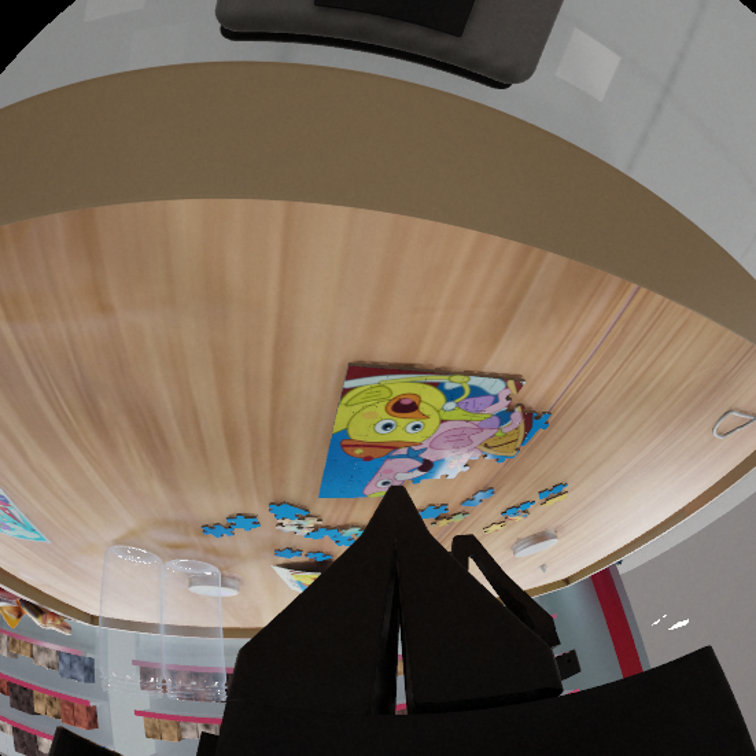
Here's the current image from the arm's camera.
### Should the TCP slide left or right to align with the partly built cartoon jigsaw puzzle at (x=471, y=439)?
The answer is right.

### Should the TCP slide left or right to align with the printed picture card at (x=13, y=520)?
The answer is left.

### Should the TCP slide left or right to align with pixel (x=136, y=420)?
The answer is left.

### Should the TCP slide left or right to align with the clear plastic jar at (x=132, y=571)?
The answer is left.

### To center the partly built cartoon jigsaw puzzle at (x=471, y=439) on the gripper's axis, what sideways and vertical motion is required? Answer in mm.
The alignment correction needed for the partly built cartoon jigsaw puzzle at (x=471, y=439) in the tool frame is 36 mm to the right and 20 mm down.

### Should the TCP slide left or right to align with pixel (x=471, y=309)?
The answer is right.

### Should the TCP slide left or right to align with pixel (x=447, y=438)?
The answer is right.

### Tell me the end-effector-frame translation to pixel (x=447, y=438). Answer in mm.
The TCP reaches pixel (x=447, y=438) after a tool-frame translation of 24 mm to the right, 16 mm down and 59 mm forward.

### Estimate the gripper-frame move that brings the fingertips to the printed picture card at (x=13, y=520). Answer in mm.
Go 315 mm to the left, 75 mm down and 19 mm forward.

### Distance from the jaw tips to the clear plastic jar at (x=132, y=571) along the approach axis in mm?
39 mm in the pointing direction.

